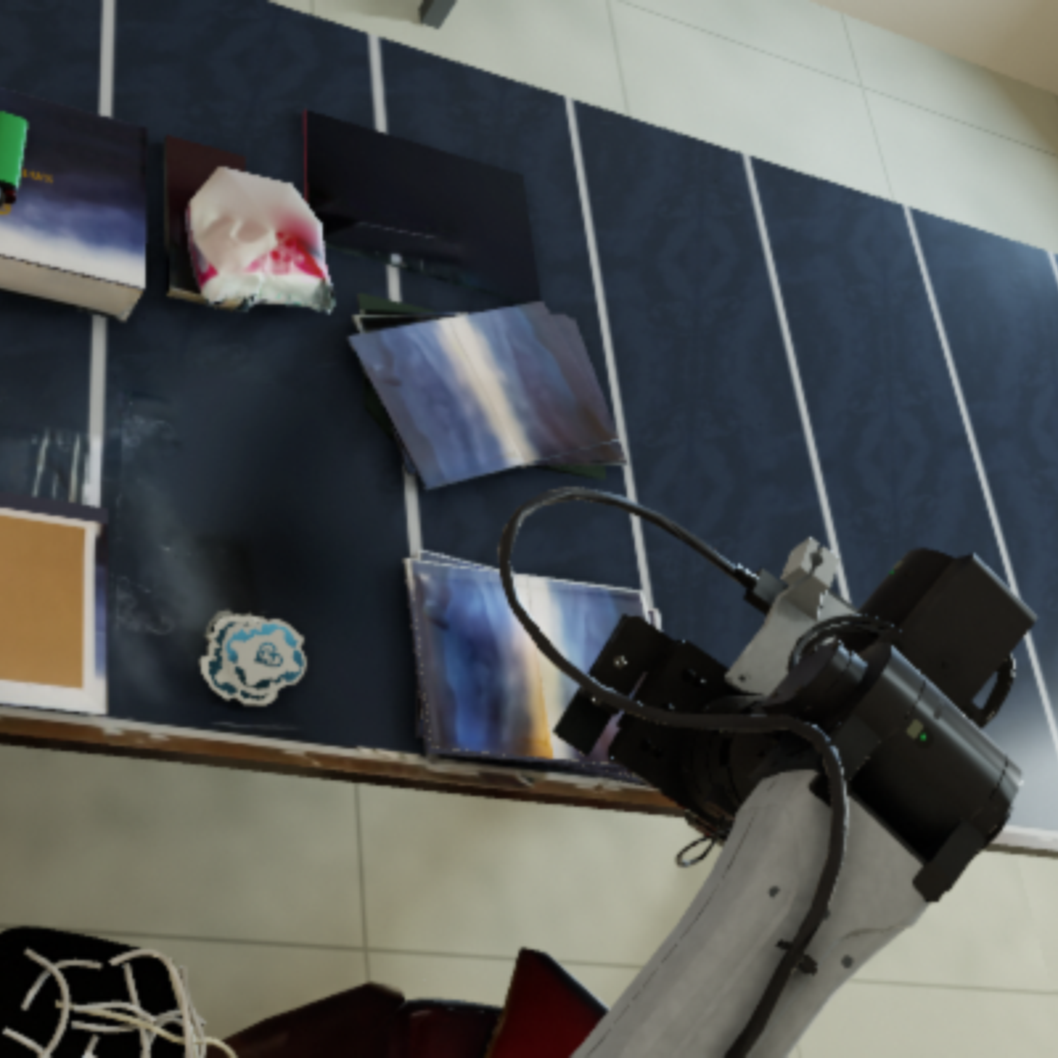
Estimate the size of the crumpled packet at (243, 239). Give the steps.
Actual size ≈ 10.8 cm
Edges: (188, 238), (322, 242)
Size in the image = √((322 − 188)² + (242 − 238)²) = 134 px
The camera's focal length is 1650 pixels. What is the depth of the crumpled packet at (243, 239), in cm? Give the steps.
Depth = focal length × actual size / size in the image = 1650 × 10.8 / 134 = 133.0 cm
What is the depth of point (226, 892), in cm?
175.6
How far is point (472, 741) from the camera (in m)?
1.17
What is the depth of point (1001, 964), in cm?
220.9
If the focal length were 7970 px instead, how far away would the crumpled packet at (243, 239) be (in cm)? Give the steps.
Depth = focal length × actual size / size in the image = 7970 × 10.8 / 134 = 642.4 cm
